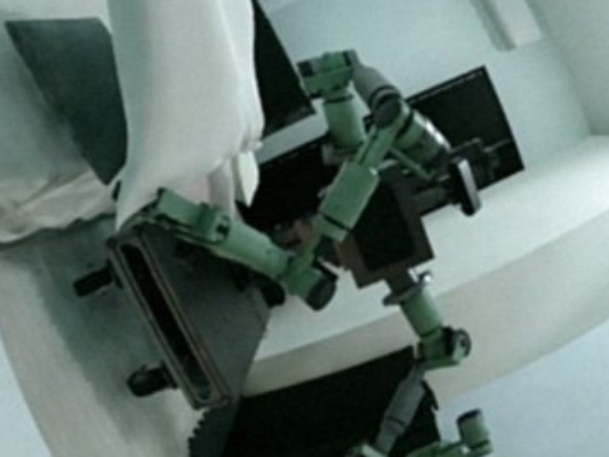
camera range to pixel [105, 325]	43.0 inches
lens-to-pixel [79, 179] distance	23.1 inches
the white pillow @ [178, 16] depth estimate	12.4 inches
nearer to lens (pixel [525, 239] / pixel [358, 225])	pixel [358, 225]
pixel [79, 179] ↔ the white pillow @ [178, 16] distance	15.6 inches
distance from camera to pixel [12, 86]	17.6 inches
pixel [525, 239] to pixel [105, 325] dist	69.0 inches
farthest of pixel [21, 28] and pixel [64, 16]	pixel [64, 16]
